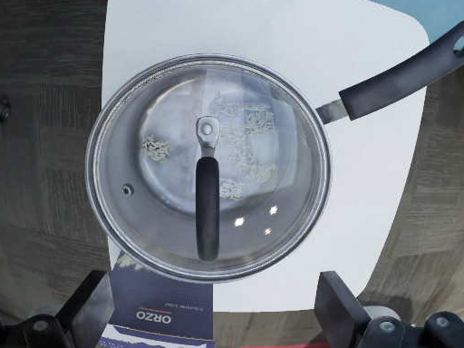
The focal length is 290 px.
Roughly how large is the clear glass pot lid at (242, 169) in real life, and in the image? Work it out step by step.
True size ≈ 16.4 cm
Endpoints: (93, 169), (326, 169)
Apparent size = 326 - 93 = 233 px
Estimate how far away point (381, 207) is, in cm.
31.1
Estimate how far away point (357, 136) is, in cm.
28.7
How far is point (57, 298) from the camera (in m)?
1.154
